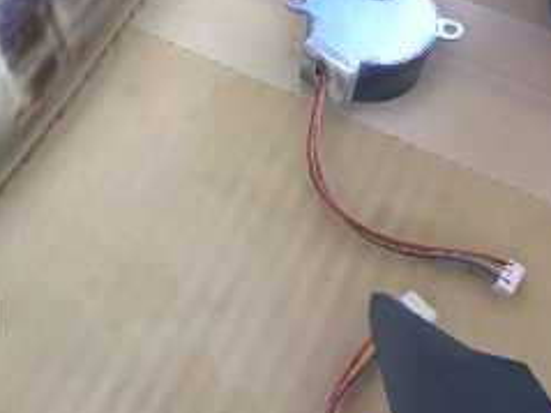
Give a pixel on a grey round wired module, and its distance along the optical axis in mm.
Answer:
(386, 44), 253 mm

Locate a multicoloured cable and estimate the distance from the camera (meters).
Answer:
(367, 349), 0.216 meters

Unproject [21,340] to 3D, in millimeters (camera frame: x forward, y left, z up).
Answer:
(213, 61, -32)

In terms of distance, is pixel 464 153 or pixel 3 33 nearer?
pixel 3 33

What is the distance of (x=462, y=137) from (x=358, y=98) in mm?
31

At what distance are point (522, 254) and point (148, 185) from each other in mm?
99

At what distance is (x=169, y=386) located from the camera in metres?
0.21

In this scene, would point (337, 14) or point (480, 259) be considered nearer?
point (480, 259)

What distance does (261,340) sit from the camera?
0.22 m

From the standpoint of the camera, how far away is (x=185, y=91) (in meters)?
0.26

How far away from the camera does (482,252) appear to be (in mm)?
239

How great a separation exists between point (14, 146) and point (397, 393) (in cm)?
14.1

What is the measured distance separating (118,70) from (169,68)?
15 millimetres

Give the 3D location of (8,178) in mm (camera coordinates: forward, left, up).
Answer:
(238, 72, 7)

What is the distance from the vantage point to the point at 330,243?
0.775ft

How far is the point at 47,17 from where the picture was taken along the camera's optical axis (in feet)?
0.76

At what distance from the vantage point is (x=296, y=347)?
0.22m

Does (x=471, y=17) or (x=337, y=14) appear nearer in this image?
(x=337, y=14)

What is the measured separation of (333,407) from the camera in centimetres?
20.4
